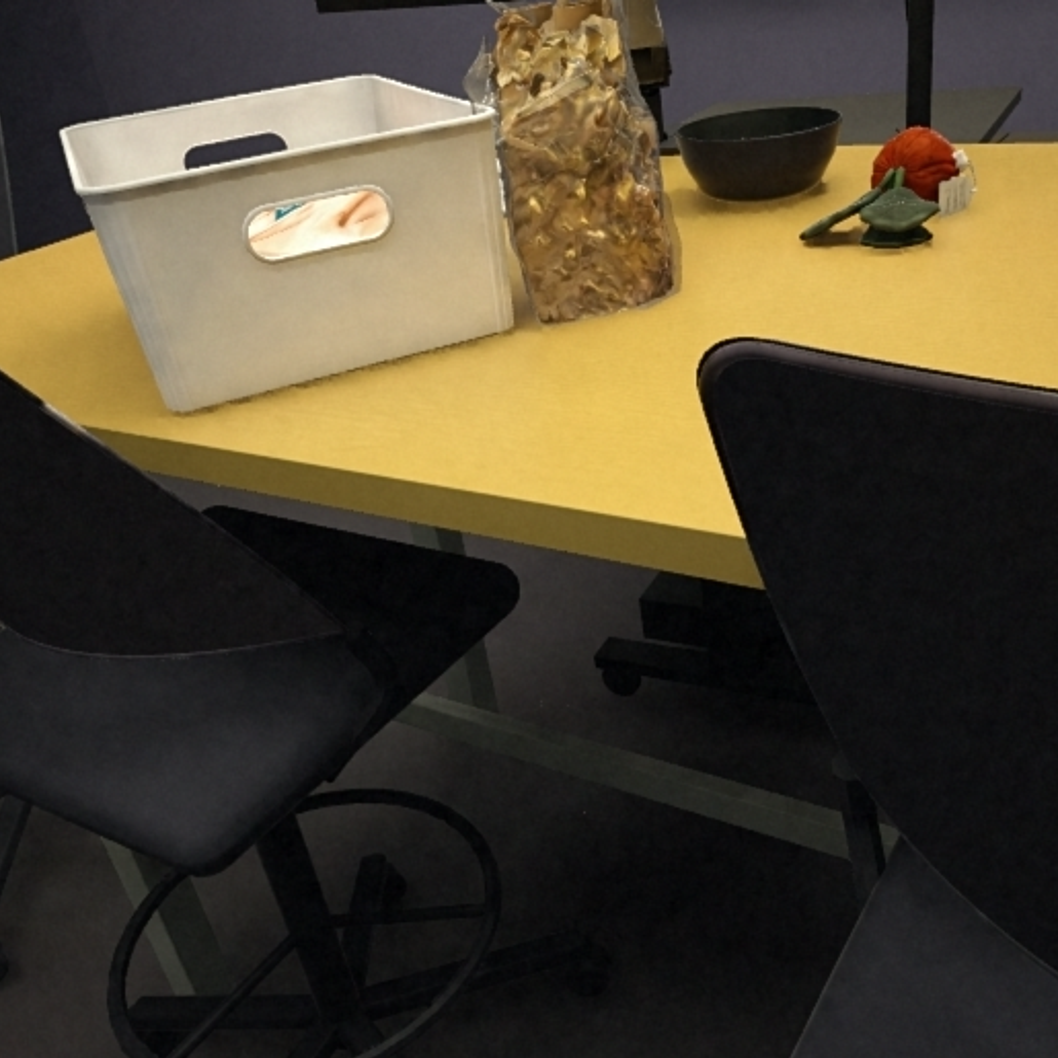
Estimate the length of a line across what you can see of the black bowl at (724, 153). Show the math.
Physical span: about 15.2 cm
Edges: (684, 162), (836, 148)
Apparent span = sqrt((836 - 684)^2 + (162 - 148)^2) = 153 px
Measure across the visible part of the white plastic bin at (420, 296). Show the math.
Physical span: about 27.2 cm
Edges: (111, 272), (500, 201)
Apparent span = sqrt((500 - 111)^2 + (272 - 201)^2) = 395 px
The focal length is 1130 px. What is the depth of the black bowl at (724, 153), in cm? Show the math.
Distance from the camera = focal length * physical span / apparent span = 1130 * 15.2 / 153 = 112.3 cm
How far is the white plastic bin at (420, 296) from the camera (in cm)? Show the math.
Distance from the camera = focal length * physical span / apparent span = 1130 * 27.2 / 395 = 77.8 cm
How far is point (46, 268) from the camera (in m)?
1.27
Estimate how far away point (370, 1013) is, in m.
1.41
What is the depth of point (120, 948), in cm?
132.1
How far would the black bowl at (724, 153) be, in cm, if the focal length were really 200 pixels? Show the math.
Distance from the camera = focal length * physical span / apparent span = 200 * 15.2 / 153 = 19.9 cm
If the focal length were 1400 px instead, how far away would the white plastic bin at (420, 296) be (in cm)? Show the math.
Distance from the camera = focal length * physical span / apparent span = 1400 * 27.2 / 395 = 96.4 cm
